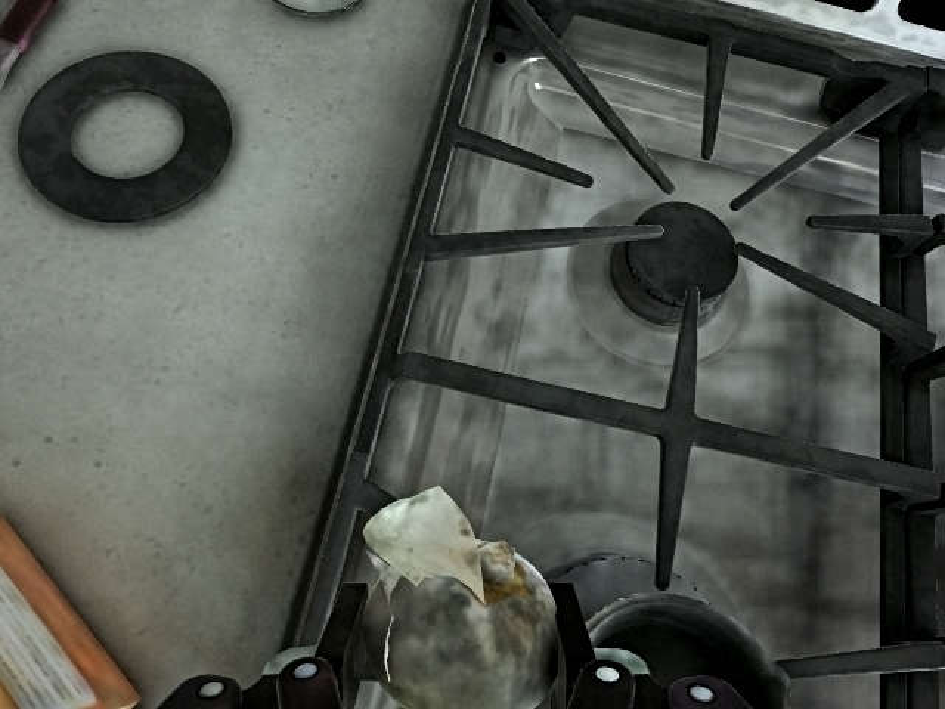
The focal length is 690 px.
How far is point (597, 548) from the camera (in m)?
0.36
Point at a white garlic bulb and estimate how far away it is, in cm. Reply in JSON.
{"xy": [455, 619], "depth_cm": 15.8}
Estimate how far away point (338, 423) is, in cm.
35.3
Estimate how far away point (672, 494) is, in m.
0.31
